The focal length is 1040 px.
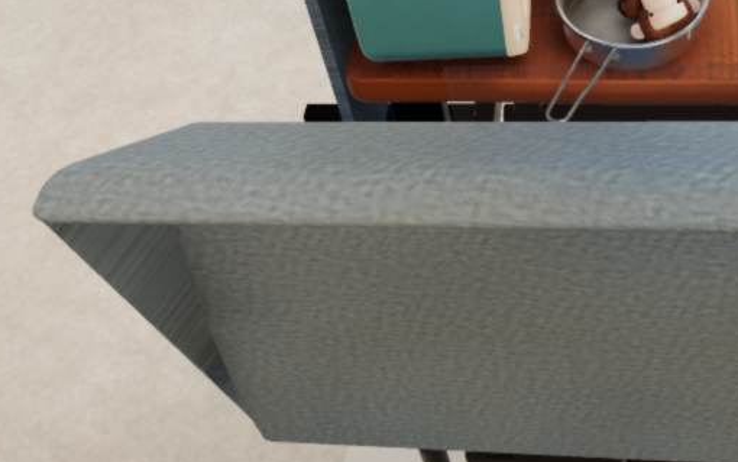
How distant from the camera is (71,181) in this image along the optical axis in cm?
51.1

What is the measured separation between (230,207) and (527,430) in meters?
0.357

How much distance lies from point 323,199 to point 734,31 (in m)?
0.323

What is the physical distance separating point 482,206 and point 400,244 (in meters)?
0.121

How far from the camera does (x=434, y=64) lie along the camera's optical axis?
26.42 inches

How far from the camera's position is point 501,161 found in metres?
0.479

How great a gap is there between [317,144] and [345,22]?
0.189 meters

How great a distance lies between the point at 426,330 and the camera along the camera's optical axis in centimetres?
64.4

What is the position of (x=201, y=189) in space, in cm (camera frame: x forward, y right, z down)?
(49.1, -7.7, -2.0)

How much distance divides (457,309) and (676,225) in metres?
0.208

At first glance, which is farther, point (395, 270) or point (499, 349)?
point (499, 349)

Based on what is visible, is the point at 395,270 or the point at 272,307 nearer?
the point at 395,270

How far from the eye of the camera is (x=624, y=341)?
2.029 ft

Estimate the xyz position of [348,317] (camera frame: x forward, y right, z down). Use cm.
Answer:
(64.5, -1.2, 5.3)

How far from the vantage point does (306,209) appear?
472 millimetres

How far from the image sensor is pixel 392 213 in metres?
0.461

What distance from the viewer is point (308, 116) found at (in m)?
1.599

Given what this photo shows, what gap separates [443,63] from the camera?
2.199ft

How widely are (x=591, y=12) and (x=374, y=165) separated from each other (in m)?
0.260

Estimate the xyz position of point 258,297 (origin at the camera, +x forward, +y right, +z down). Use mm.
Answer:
(641, -66, 40)
